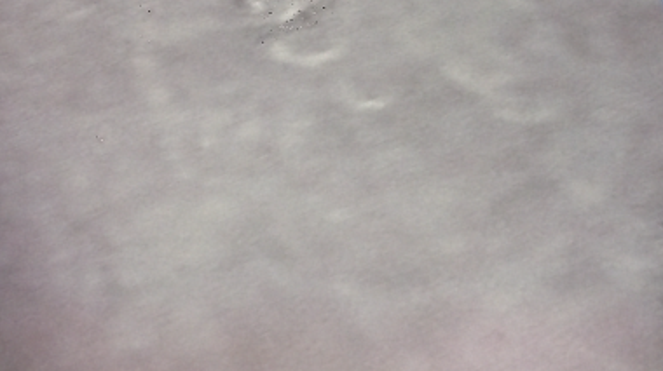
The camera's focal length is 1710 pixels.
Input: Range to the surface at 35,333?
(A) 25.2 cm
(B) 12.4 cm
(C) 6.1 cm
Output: A
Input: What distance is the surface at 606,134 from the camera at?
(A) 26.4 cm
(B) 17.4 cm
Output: A
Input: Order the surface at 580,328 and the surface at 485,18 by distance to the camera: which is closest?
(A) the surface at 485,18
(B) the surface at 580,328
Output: B
